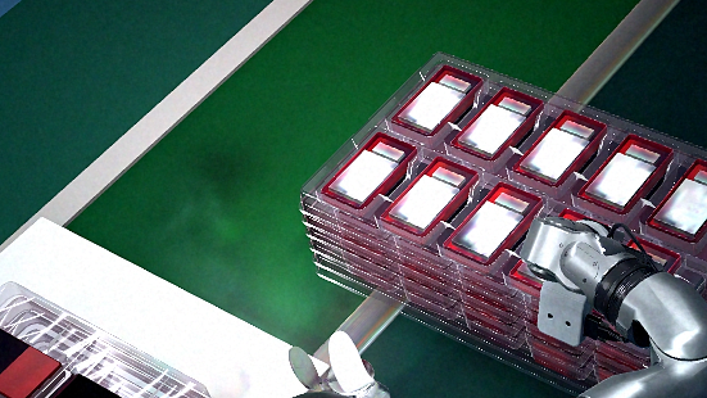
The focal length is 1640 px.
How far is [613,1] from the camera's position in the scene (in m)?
2.23

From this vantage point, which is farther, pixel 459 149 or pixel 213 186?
pixel 213 186

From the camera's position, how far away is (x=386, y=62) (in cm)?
221.4

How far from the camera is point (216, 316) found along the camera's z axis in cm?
192.2

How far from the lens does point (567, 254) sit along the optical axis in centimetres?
147.7

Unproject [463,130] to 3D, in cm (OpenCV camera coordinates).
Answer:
(12.8, -7.9, 190.0)

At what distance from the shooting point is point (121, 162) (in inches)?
84.49

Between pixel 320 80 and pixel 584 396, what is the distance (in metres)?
0.95

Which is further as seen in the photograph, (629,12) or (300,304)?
(629,12)

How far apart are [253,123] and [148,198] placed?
0.18 m

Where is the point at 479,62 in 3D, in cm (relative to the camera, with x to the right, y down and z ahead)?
(16.7, -18.2, 218.4)

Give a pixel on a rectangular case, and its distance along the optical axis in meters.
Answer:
(503, 122), 1.898 meters

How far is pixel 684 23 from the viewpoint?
216.7 cm

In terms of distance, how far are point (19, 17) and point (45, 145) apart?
0.30 meters

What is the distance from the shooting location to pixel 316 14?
2.31 metres

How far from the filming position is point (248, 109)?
86.21 inches

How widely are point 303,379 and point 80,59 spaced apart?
0.86 meters

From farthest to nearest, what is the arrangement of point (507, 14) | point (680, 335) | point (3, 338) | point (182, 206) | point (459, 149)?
point (507, 14) → point (182, 206) → point (459, 149) → point (3, 338) → point (680, 335)
